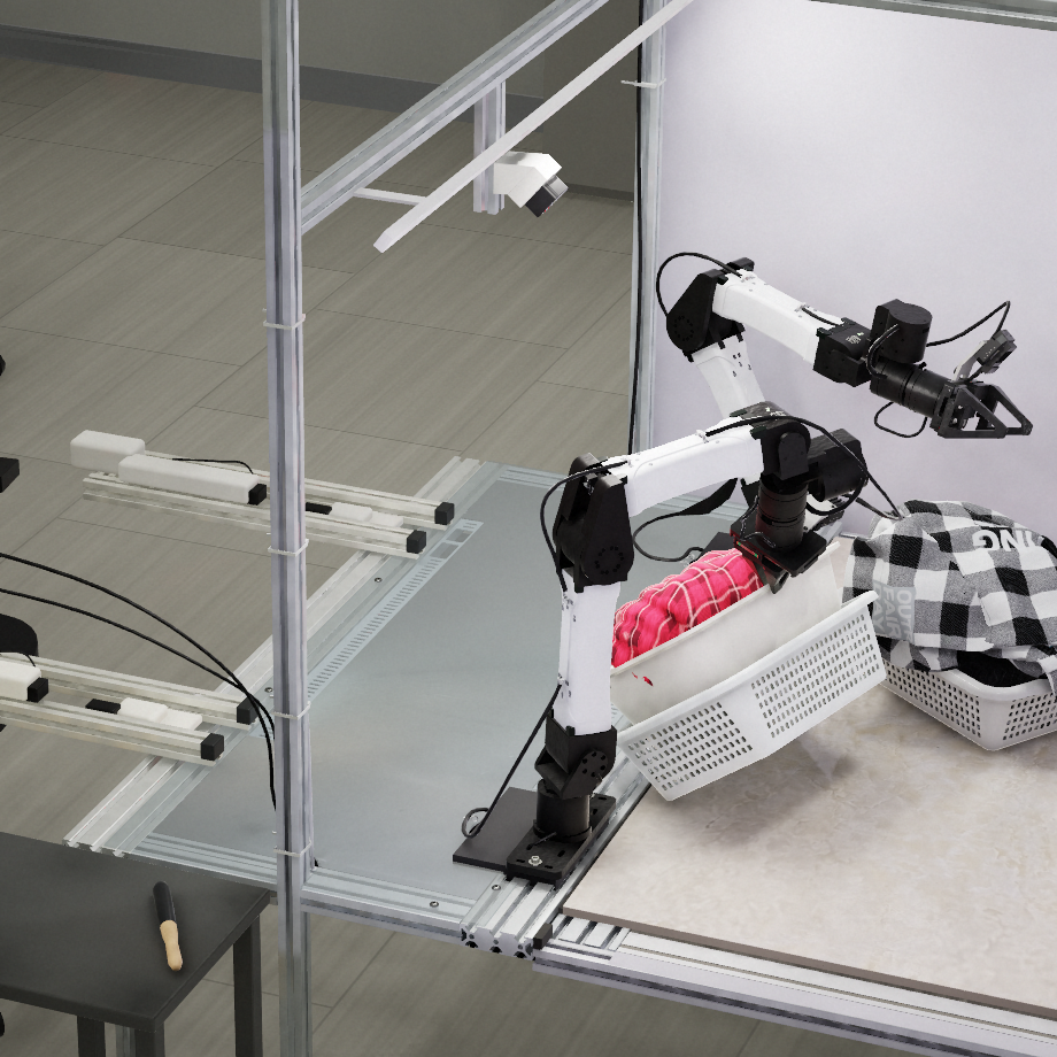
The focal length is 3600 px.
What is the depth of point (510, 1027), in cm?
532.5
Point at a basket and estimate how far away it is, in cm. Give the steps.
Location: (712, 631)
Edges: (626, 717), (838, 596)
Size in pixels = √((838 − 626)² + (717 − 596)²) = 244 px
Actual size ≈ 30.6 cm
Distance from the camera = focal length × actual size / size in pixels = 3600 × 30.6 / 244 = 451.5 cm
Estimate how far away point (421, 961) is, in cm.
548.8
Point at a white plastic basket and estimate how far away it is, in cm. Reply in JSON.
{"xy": [998, 733], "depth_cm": 450.8}
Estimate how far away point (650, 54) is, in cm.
493.2
